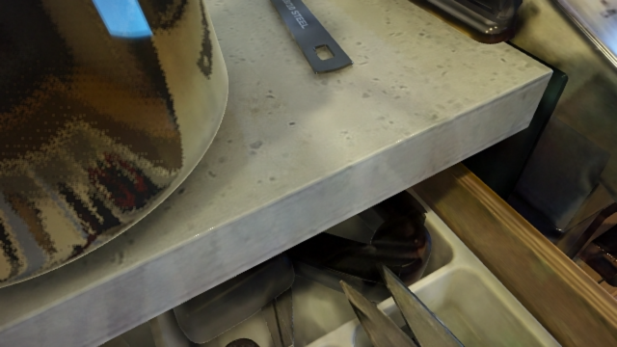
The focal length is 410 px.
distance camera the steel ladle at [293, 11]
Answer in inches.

9.6 inches.

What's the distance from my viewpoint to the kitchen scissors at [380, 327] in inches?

8.8 inches.

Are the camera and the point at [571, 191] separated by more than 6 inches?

Yes.

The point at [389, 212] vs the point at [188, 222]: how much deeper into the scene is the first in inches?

5.3 inches.

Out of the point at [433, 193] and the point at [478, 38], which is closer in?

The point at [478, 38].

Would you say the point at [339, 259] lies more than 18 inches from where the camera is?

No.

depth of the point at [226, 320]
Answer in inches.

10.4 inches.

